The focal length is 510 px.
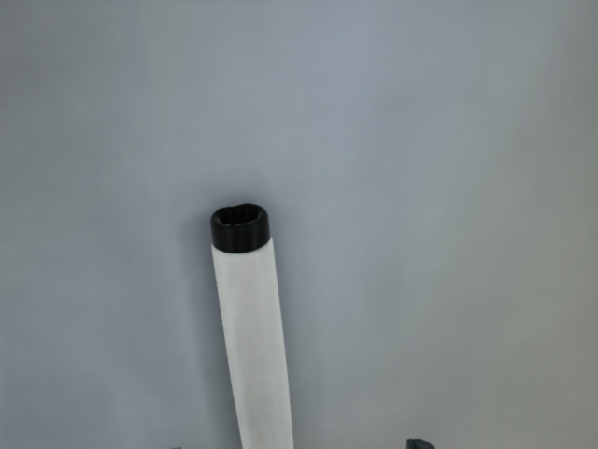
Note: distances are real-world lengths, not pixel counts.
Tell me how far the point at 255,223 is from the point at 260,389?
3.5 centimetres

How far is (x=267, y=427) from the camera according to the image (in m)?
0.101

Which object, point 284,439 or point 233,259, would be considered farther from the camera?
point 284,439

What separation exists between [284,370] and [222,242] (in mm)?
32

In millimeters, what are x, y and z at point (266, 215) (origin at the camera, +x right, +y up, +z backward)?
(-5, 1, -85)

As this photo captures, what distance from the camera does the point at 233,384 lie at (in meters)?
0.100

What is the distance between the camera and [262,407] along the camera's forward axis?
99mm

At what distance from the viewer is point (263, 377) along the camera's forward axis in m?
0.095

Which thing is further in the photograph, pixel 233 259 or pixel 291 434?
pixel 291 434

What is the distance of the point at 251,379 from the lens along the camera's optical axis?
95 millimetres

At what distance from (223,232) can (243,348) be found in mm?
24

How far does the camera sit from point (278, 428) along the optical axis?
0.103 m

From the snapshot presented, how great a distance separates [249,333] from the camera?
3.56 inches

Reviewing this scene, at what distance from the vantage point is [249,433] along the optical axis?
10.3cm

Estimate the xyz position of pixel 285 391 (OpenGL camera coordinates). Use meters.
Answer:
(-0.003, -0.033, -0.101)
